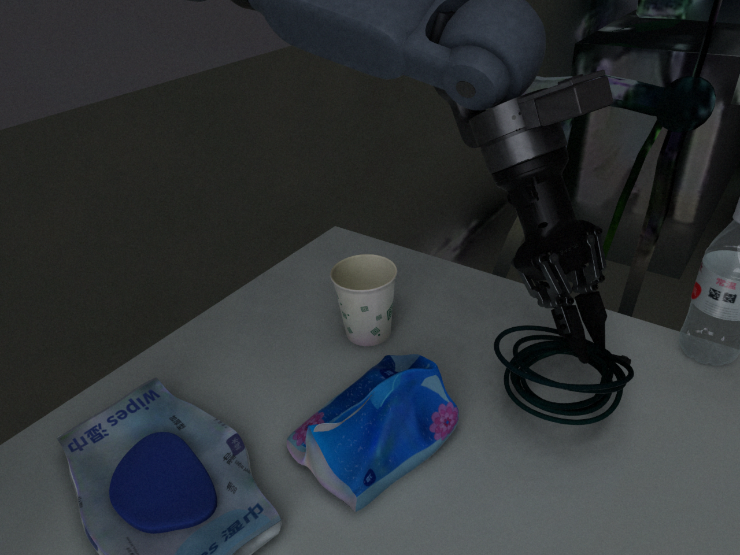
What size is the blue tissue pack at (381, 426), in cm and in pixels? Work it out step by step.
True span ≈ 14.2 cm
Opposite edges: (316, 479), (442, 378)
Span in the image = √((442 - 316)² + (479 - 378)²) = 161 px
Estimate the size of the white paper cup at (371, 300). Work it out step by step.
True span ≈ 10.3 cm
Opposite edges: (358, 254), (383, 342)
Span in the image = √((383 - 358)² + (342 - 254)²) = 91 px
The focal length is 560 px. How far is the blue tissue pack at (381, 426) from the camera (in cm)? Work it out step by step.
Distance = focal length × true span / span in the image = 560 × 14.2 / 161 = 49.4 cm
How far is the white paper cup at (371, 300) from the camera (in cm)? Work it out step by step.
Distance = focal length × true span / span in the image = 560 × 10.3 / 91 = 63.4 cm
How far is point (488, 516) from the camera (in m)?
0.448
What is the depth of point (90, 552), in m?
0.443
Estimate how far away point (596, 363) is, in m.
0.539
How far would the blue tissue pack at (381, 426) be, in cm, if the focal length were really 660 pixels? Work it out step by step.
Distance = focal length × true span / span in the image = 660 × 14.2 / 161 = 58.2 cm
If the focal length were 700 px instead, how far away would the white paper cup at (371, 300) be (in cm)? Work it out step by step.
Distance = focal length × true span / span in the image = 700 × 10.3 / 91 = 79.2 cm
